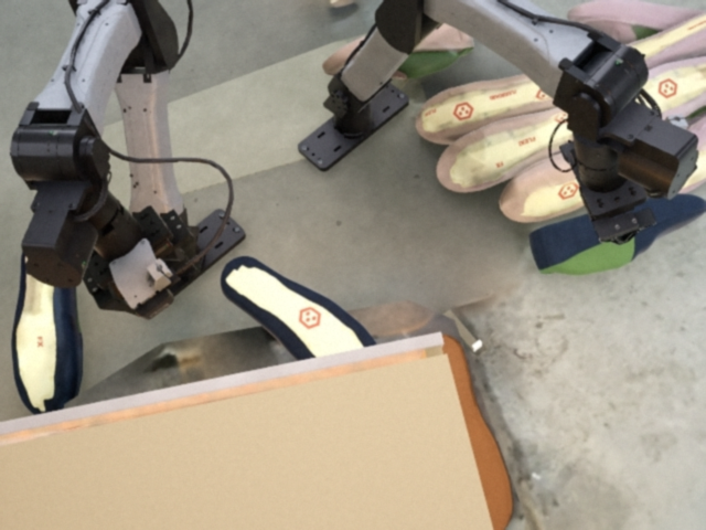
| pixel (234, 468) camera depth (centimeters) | 48 |
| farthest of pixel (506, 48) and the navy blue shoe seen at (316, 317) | navy blue shoe seen at (316, 317) |
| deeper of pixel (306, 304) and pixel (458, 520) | pixel (306, 304) |
